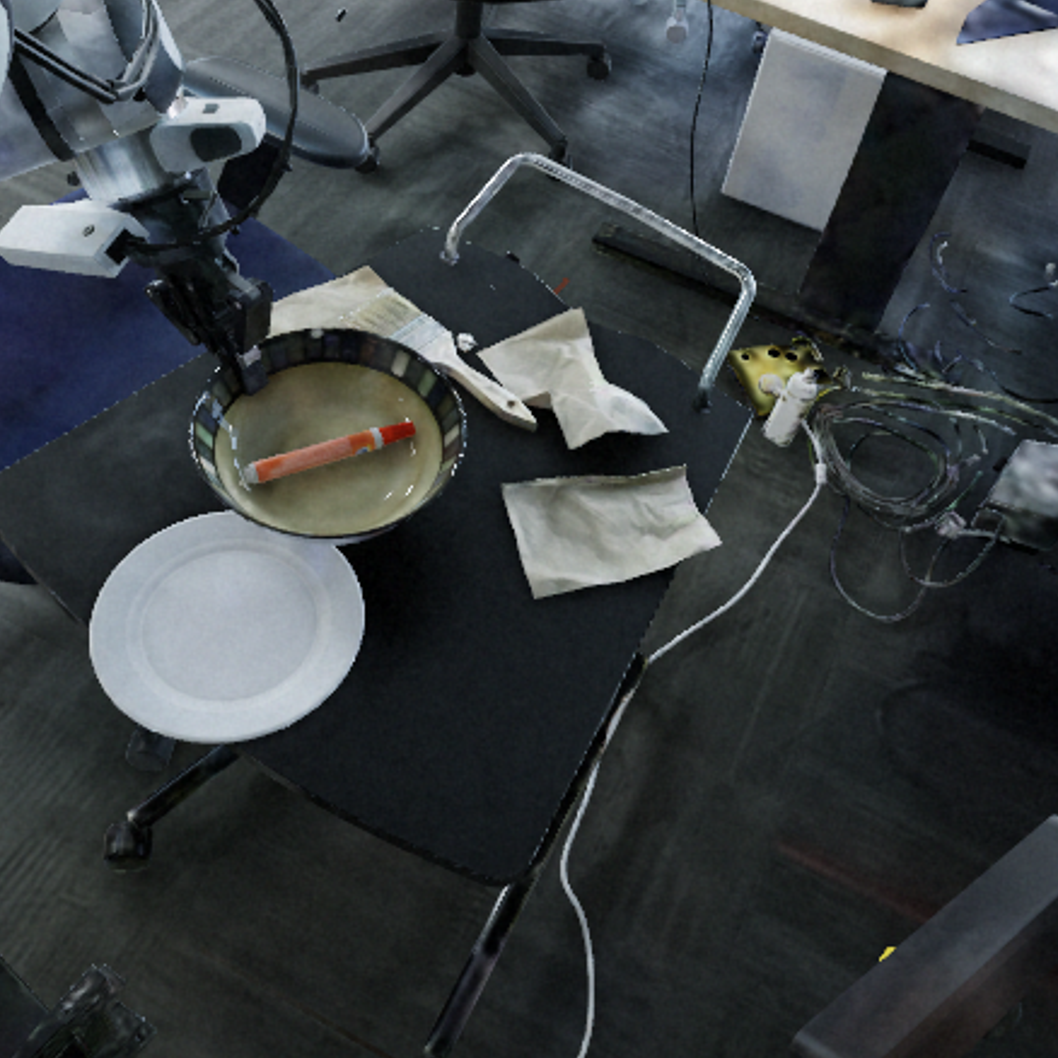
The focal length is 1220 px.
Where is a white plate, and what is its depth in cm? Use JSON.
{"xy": [293, 612], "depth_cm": 91.3}
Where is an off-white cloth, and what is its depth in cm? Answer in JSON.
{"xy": [576, 525], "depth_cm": 100.9}
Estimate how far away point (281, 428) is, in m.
0.961
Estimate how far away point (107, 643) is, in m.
0.863
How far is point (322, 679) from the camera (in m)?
0.873
